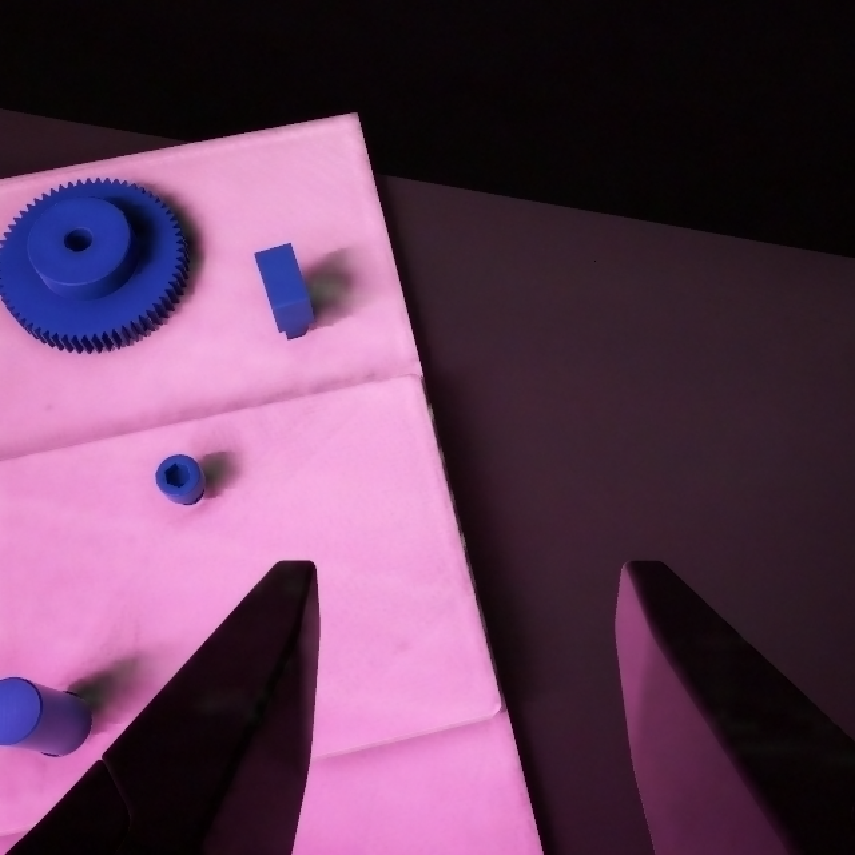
Give the end-effector-frame move to the spot at pixel (x=481, y=684), all three parts. (in millimetres) 11 to the right / 132 down / 117 forward
To grab the large blue disc, do I steer left or right? left
If the gripper were to line up with the spot at pixel (x=700, y=564), would it shift left or right? right
